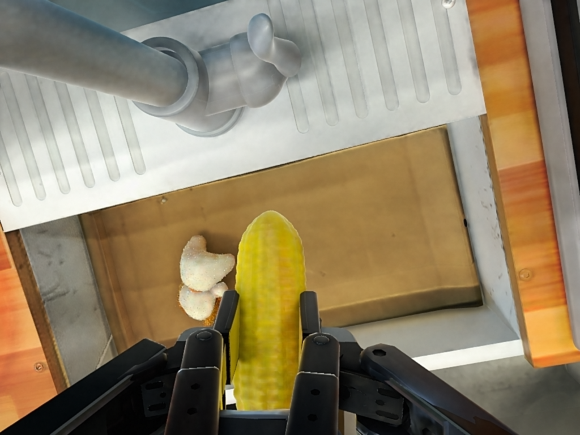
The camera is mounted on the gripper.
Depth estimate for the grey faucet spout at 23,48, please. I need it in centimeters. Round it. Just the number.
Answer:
10
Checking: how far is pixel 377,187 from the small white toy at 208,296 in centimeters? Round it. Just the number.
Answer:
17
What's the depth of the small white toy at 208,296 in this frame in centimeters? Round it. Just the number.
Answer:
35
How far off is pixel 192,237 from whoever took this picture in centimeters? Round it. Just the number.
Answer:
37
